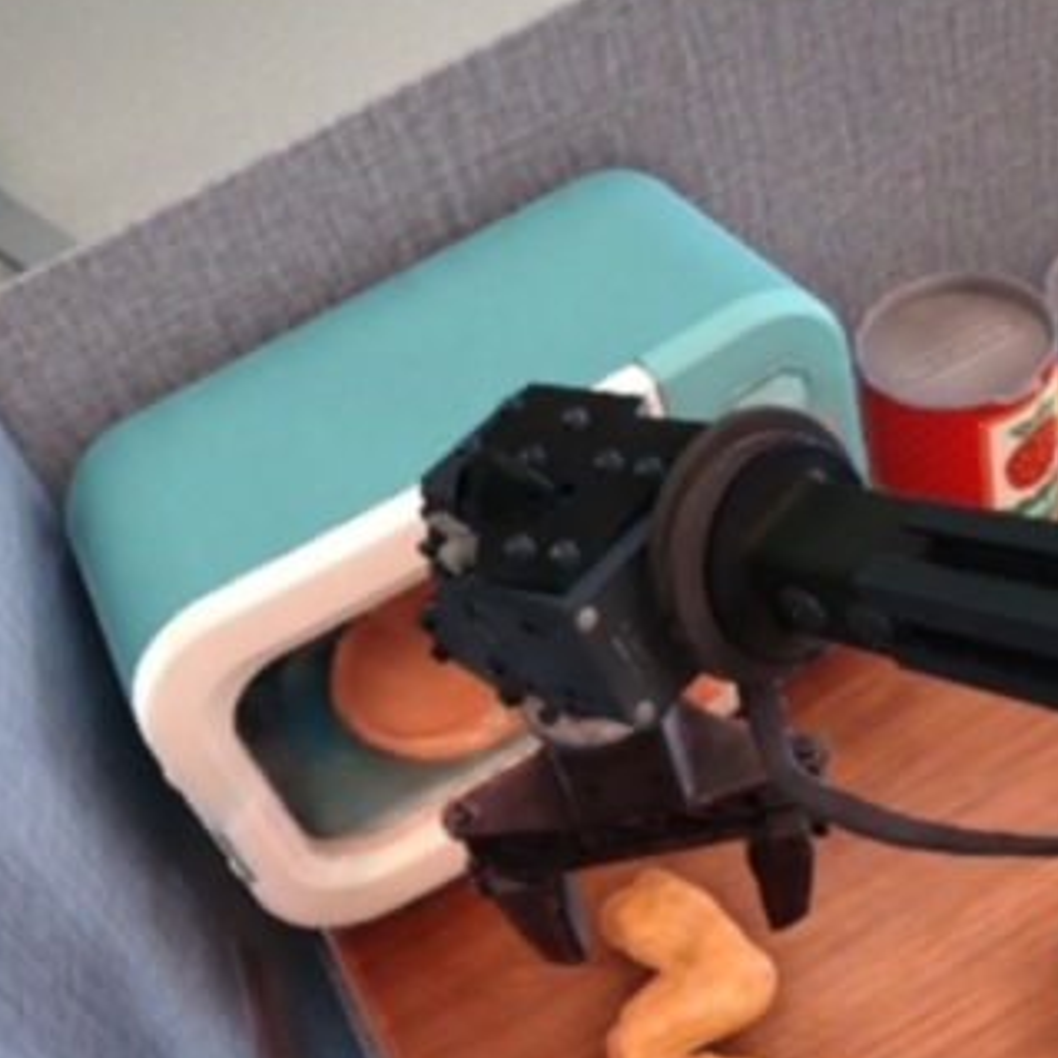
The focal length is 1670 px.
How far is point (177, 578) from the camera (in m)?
0.454
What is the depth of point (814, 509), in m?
0.280
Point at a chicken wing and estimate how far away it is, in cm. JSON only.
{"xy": [671, 913], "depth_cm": 49.5}
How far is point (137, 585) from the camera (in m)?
0.461
